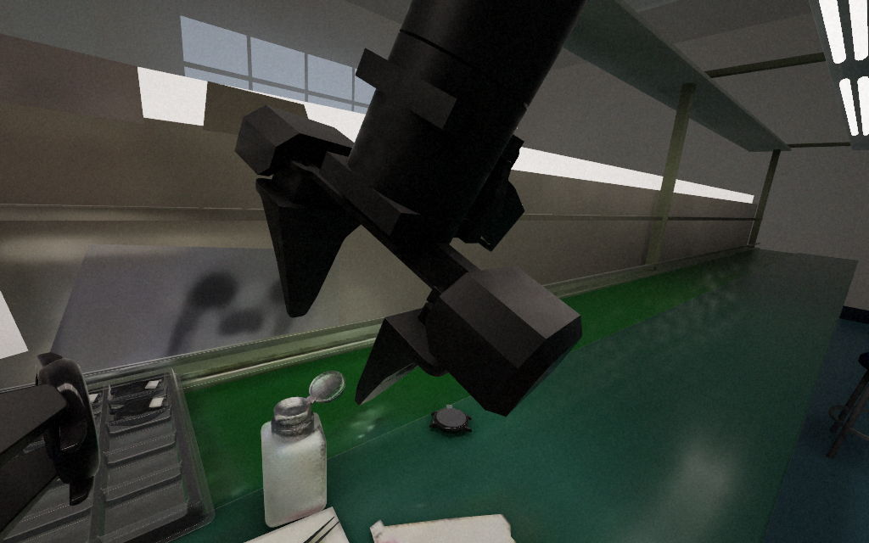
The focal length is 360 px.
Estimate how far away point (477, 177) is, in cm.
14.0
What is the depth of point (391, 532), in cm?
31.4
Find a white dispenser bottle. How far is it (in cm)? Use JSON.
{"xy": [303, 481], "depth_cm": 31.4}
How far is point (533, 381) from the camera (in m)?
0.106
